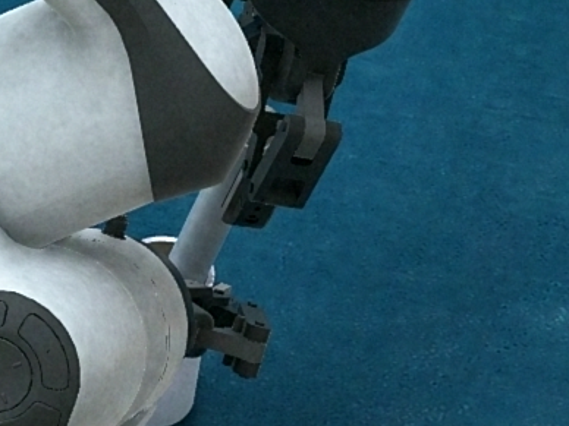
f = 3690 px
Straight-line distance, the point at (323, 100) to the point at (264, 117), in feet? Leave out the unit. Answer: 0.1
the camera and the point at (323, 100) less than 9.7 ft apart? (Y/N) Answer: Y.
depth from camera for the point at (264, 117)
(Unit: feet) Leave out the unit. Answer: 5.4
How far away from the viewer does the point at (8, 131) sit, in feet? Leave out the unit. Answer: 4.9
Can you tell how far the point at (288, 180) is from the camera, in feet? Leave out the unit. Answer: 5.4
